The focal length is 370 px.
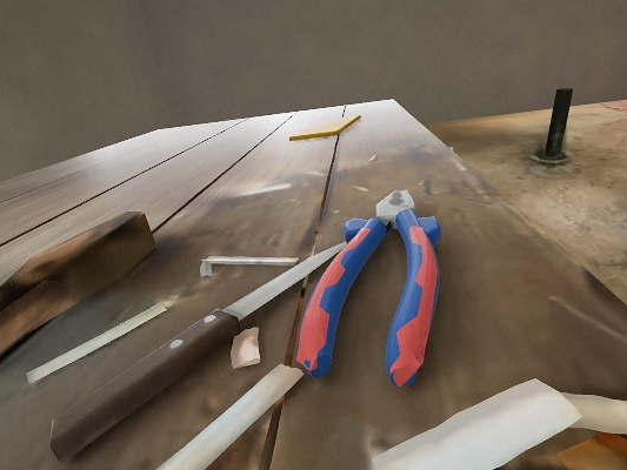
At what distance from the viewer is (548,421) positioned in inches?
4.41

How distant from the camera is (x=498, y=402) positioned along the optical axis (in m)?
0.123

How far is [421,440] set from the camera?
0.385ft

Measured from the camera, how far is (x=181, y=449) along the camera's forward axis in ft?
0.428

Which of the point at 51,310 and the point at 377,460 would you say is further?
the point at 51,310

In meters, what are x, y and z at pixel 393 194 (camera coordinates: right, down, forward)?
(0.066, -0.033, 0.299)

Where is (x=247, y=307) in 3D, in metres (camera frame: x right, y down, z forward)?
(-0.034, 0.038, 0.194)

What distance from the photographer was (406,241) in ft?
0.731

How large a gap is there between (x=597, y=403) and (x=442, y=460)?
56 millimetres

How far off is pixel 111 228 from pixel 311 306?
172 mm

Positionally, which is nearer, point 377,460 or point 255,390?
point 377,460

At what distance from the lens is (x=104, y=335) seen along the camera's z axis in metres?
0.197

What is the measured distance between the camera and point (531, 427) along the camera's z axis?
112 mm

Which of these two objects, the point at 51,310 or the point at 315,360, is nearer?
the point at 315,360

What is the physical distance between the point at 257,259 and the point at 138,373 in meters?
0.117

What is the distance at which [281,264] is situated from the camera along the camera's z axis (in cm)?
24.4
